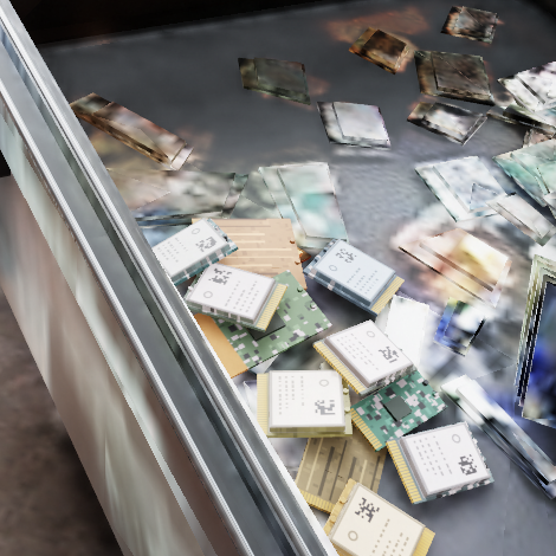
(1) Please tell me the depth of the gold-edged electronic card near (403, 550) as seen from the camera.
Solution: It's 24.3 centimetres away.
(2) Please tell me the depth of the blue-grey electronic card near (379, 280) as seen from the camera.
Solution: It's 29.5 centimetres away.
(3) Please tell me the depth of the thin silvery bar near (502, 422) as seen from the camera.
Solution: It's 27.4 centimetres away.
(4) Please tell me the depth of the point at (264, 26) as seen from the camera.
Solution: It's 37.9 centimetres away.
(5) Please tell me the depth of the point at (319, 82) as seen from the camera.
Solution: It's 36.3 centimetres away.
